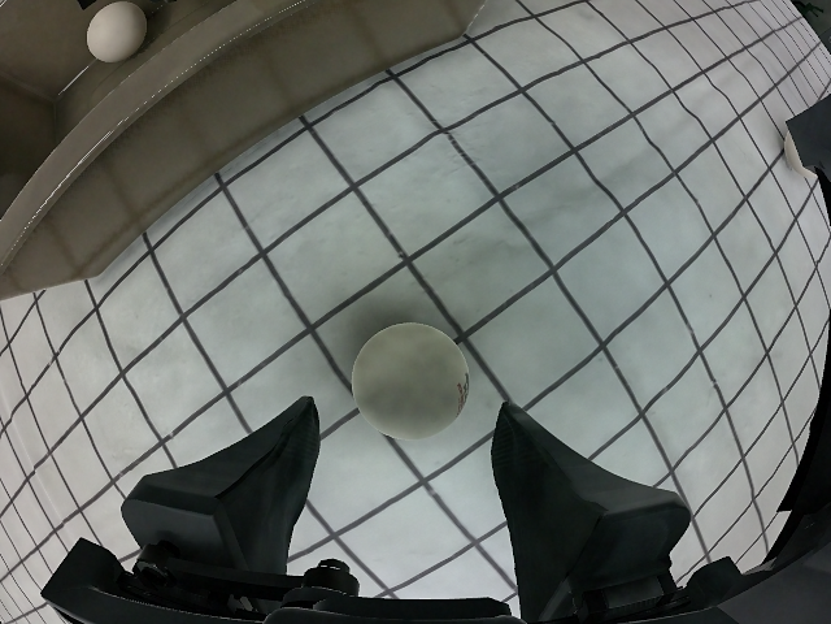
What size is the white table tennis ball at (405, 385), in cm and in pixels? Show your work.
Actual size ~ 3.8 cm
Edge pixels: (368, 423), (451, 340)
Size in pixels = sqrt((451 - 368)**2 + (423 - 340)**2) = 117 px
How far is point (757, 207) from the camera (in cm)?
15.7
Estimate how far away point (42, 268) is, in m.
0.096
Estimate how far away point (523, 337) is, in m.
0.151
